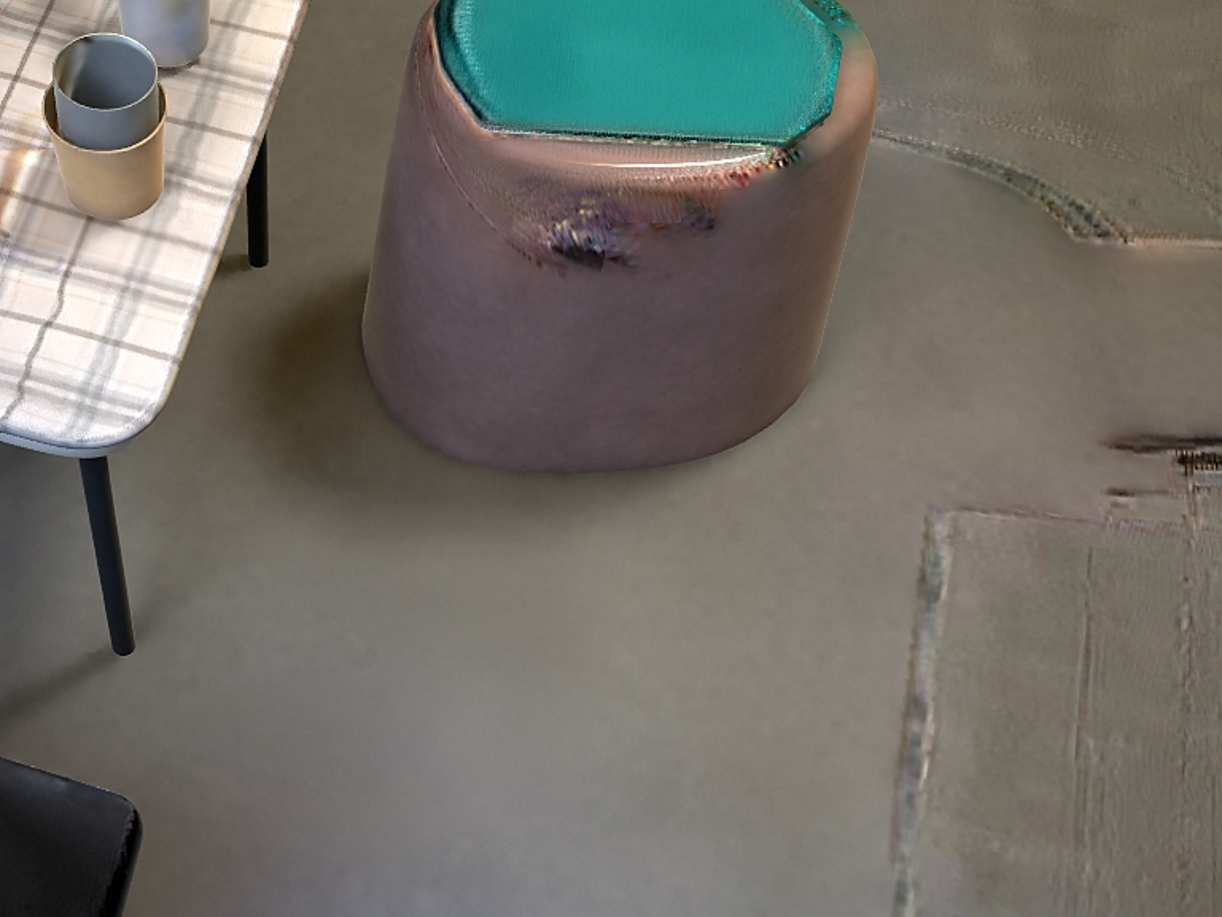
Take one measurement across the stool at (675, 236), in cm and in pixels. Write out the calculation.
Actual span ≈ 44.0 cm
Endpoints: (375, 236), (848, 236)
Span in pixels = 848 - 375 = 473 px
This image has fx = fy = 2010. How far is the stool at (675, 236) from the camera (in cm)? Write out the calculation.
Depth = focal length × actual span / span in pixels = 2010 × 44.0 / 473 = 187.0 cm
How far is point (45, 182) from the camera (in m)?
1.513
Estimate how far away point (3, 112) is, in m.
1.542
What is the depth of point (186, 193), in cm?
152.6
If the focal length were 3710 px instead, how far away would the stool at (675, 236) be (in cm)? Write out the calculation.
Depth = focal length × actual span / span in pixels = 3710 × 44.0 / 473 = 345.1 cm
